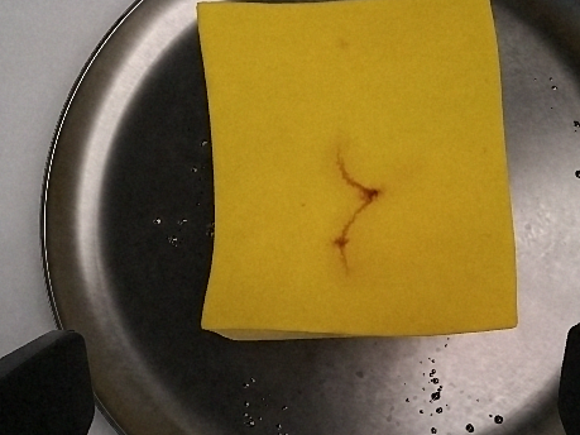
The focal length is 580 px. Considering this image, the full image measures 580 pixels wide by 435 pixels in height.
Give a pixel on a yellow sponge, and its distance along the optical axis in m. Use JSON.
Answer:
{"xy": [364, 167], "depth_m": 0.192}

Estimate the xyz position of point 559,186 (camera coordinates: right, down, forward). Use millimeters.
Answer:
(117, -14, 245)

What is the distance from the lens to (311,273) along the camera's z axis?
0.188 meters

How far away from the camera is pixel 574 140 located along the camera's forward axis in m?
0.248

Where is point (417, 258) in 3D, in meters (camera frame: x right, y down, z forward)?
(0.041, 0.013, 0.185)

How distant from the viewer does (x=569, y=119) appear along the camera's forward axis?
0.819 feet

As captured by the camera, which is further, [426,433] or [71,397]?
[426,433]

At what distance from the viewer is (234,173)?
0.197 metres

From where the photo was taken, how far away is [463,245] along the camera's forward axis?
0.605 feet

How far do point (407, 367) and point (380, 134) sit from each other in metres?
0.103

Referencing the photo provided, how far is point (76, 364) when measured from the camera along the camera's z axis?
4.64 inches

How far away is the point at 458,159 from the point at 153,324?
0.146 meters

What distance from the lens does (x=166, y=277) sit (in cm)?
25.8

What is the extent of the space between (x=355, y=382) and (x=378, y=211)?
87 mm

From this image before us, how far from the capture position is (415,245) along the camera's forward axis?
186 millimetres

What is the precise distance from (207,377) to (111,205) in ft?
0.283
